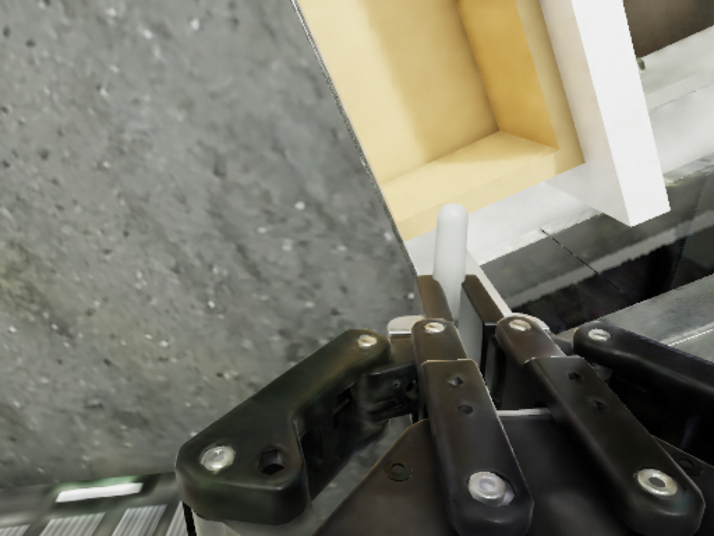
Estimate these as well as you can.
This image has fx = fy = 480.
The camera sees the spot at 511,92 at a depth of 287 millimetres.
Between the spot at 487,411 and the spot at 667,87, the distance is 719 millimetres.
Of the spot at 473,501 and the spot at 667,87, the one nearer the lens is the spot at 473,501.
Of the spot at 73,43 and the spot at 487,411, the more remote from the camera is the spot at 73,43.
The camera is separated from the spot at 446,2 by 318 millimetres.
